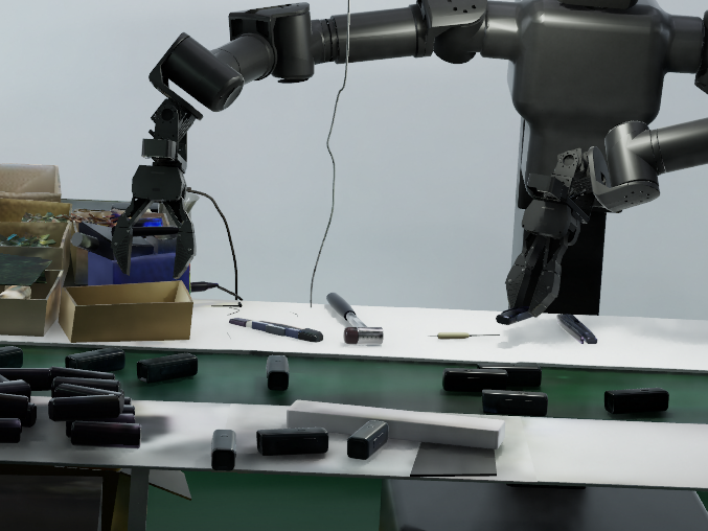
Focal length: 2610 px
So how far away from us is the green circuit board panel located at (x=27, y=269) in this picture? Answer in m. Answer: approx. 4.23 m
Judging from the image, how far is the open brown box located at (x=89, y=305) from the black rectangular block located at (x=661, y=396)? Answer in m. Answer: approx. 0.90 m
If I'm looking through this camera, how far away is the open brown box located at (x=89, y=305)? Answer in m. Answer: approx. 4.08 m
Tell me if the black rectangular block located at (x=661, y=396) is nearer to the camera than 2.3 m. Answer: no
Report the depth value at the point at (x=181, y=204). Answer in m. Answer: approx. 4.17 m
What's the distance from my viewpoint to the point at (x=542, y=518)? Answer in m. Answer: approx. 4.67 m
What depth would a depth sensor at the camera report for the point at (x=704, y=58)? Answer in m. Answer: approx. 4.49 m
